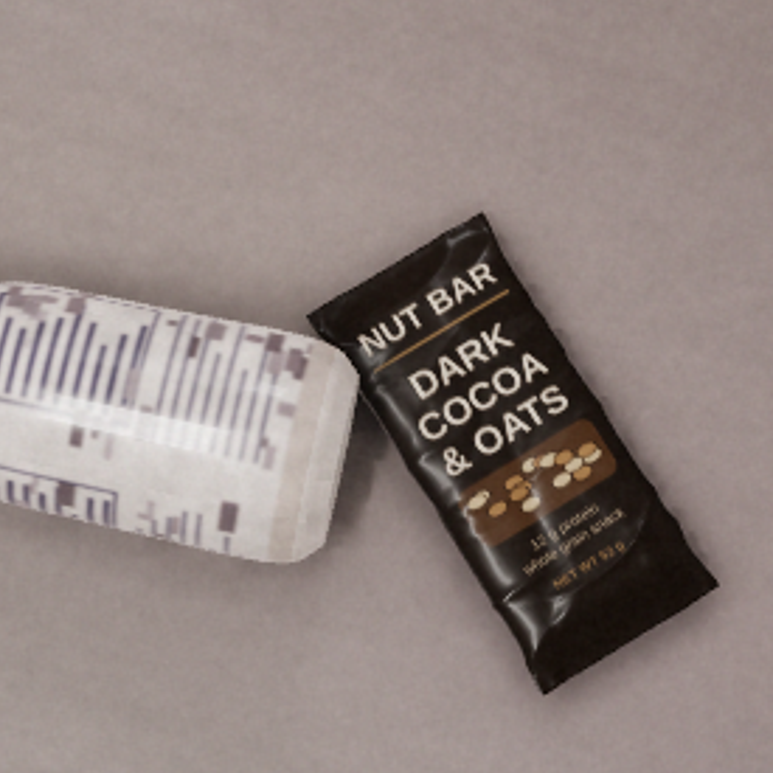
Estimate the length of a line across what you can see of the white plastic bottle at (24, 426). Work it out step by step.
Physical span ≈ 6.3 cm
Endpoints: (8, 503), (56, 286)
Span in the image = √((56 − 8)² + (503 − 286)²) = 222 px
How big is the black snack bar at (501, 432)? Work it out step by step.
Physical span ≈ 13.2 cm
Endpoints: (396, 264), (631, 640)
Span in the image = √((631 − 396)² + (640 − 264)²) = 443 px
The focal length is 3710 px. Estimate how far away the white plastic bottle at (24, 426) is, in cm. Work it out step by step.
Depth = focal length × physical span ÷ span in the image = 3710 × 6.3 ÷ 222 = 105.3 cm
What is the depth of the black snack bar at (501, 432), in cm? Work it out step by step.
Depth = focal length × physical span ÷ span in the image = 3710 × 13.2 ÷ 443 = 110.5 cm
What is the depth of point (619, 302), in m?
1.121
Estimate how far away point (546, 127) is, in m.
1.128
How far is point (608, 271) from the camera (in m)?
1.122
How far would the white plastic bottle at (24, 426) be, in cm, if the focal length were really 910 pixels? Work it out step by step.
Depth = focal length × physical span ÷ span in the image = 910 × 6.3 ÷ 222 = 25.8 cm
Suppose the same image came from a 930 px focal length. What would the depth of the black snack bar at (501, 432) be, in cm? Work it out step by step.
Depth = focal length × physical span ÷ span in the image = 930 × 13.2 ÷ 443 = 27.7 cm
